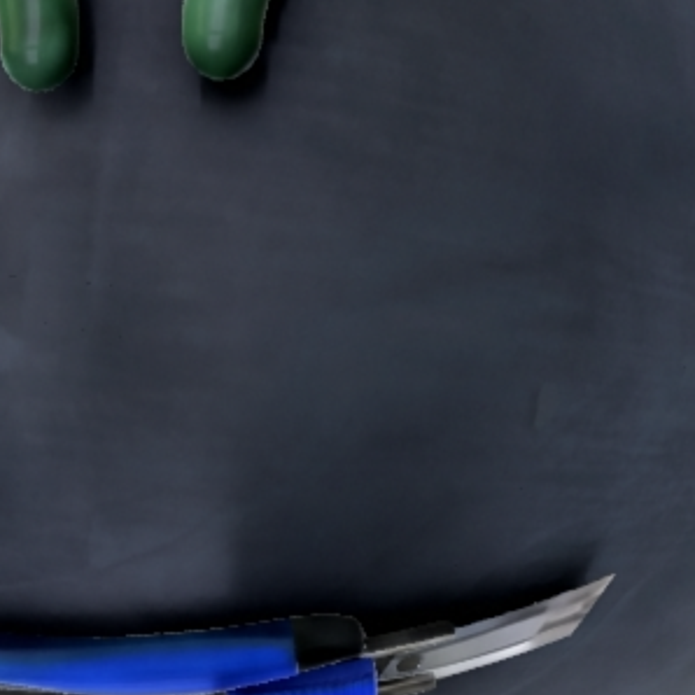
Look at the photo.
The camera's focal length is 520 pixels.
Could you figure out which of the spot at (642,574) and the spot at (313,686) is farther away? -> The spot at (642,574).
Could you figure out which of the spot at (656,409) and the spot at (406,87) is farther away? -> The spot at (656,409).
How far does the camera sit from the spot at (344,689)? A rough figure will do. -> 4 inches.
What's the straight distance from the spot at (406,87) over to the spot at (54,635)? A rough figure will do. -> 5 inches.
What's the distance to the spot at (54,635) from the camera position? A rough figure will do. -> 4 inches.
At what distance from the camera does the spot at (31,413) appear? A rough figure will do. -> 3 inches.
Length of the straight line joining the spot at (642,574) and the spot at (31,413)? A rough figure will do. -> 6 inches.
